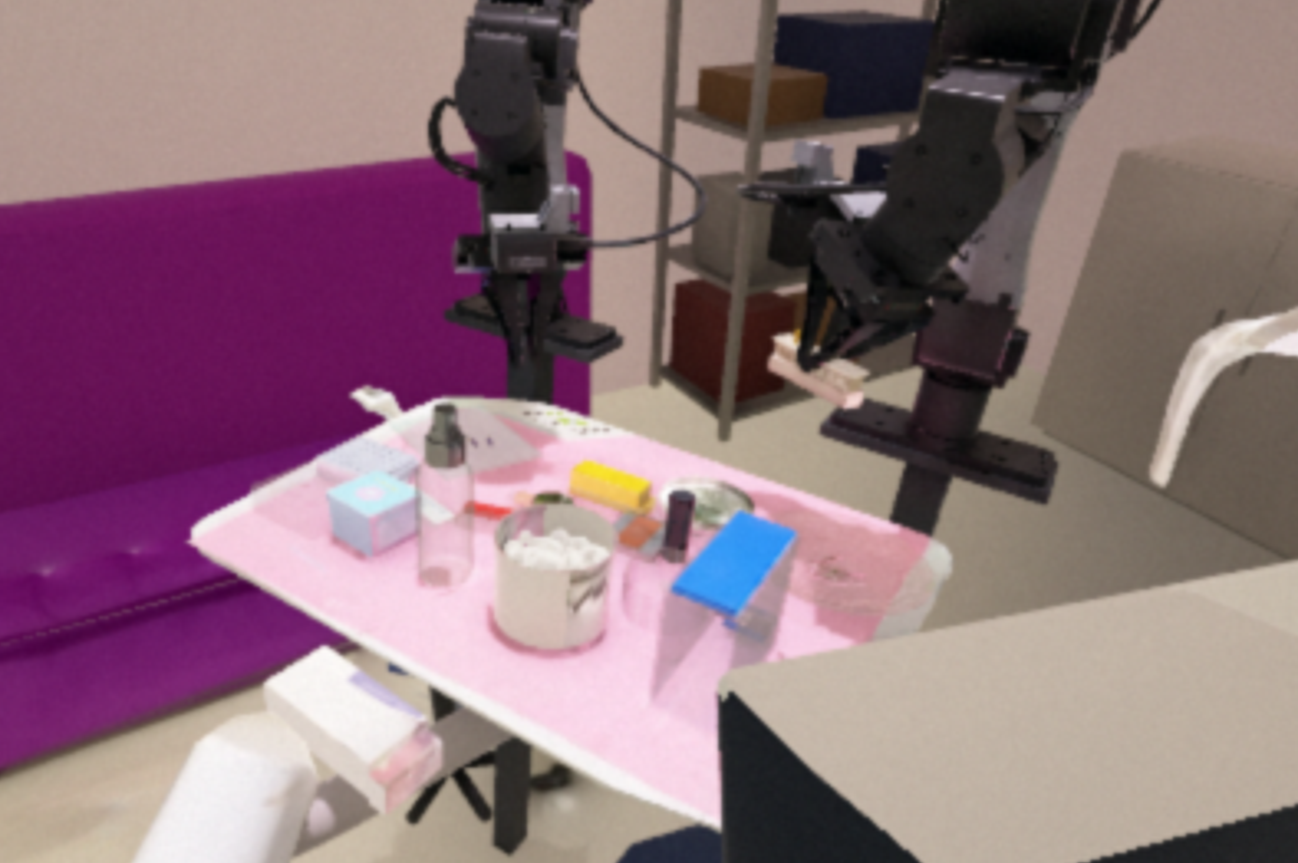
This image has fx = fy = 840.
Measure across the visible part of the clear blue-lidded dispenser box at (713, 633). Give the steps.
Real span ≈ 12.6 cm
Endpoints: (692, 727), (742, 511)
Apparent span = √((742 - 692)² + (727 - 511)²) = 222 px
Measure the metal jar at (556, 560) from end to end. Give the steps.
Real span ≈ 9.4 cm
Endpoints: (556, 504), (556, 648)
Apparent span = 648 - 504 = 144 px
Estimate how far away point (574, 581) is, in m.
0.48
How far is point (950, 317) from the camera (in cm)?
71.4
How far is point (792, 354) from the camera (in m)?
0.62
